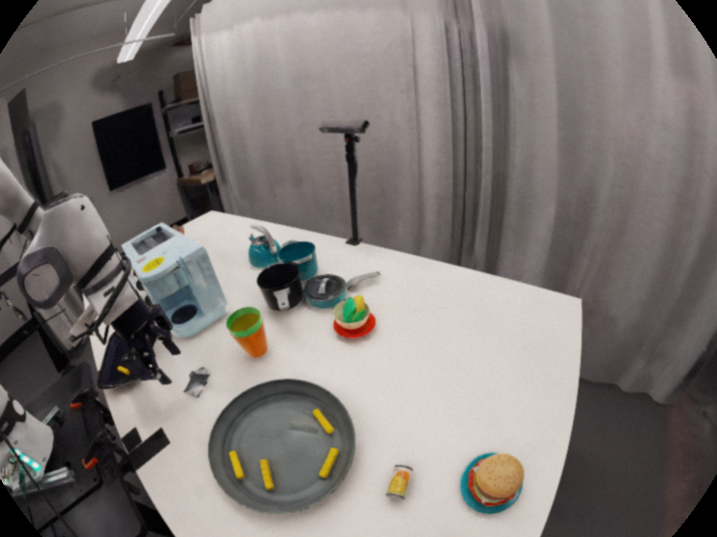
which of the point at x=174, y=501 and the point at x=466, y=28 does the camera see from farther away
Reply in plain English.
The point at x=466, y=28 lies farther out.
Is the toy hamburger near x=504, y=479 farther from the camera than the orange cup near x=254, y=341? Reply YES or NO.
NO
between the light blue coffee maker near x=170, y=284 and the round grey dish near x=288, y=426 which is further from camera
Reply in plain English.
Looks like the light blue coffee maker.
does the black pot near x=279, y=290 sit further than 1200 mm away from the lens
Reply YES or NO.
NO
How much distance separates the camera from the point at x=179, y=430? Reply in plain English.
I'd estimate 423 mm.
From the camera, how far is the point at x=317, y=133? Reply in plain English.
About 1423 mm.
